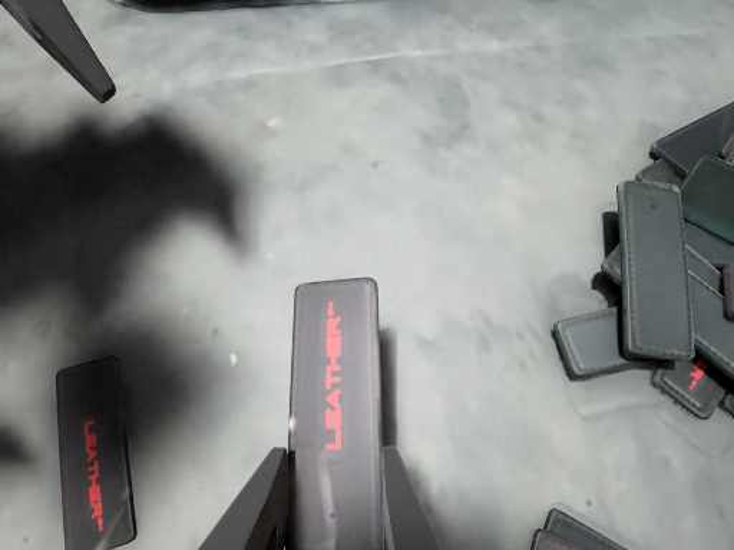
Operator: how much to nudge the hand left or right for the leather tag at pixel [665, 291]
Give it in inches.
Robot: right by 4in
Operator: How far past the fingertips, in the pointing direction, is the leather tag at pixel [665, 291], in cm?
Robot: 6cm
